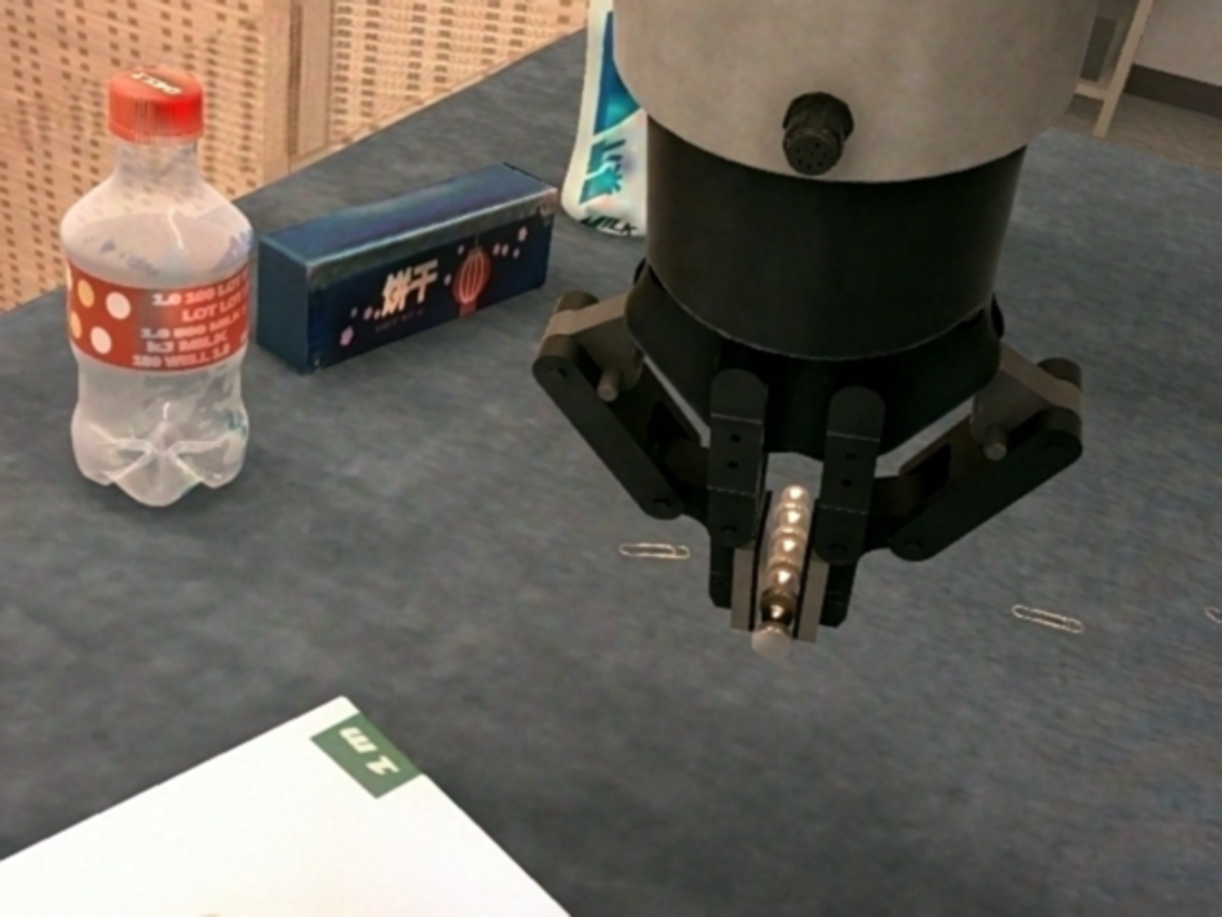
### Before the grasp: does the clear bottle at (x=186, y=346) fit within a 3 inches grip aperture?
Yes.

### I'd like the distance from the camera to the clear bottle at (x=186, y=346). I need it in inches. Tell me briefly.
Looks like 18.9 inches.

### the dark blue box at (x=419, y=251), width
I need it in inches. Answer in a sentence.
That'd be about 2.5 inches.

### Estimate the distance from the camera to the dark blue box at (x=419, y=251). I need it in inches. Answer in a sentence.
The camera is 25.0 inches from the dark blue box at (x=419, y=251).

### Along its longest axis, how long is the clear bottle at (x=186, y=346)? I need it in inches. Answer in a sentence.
It comes to about 5.1 inches.

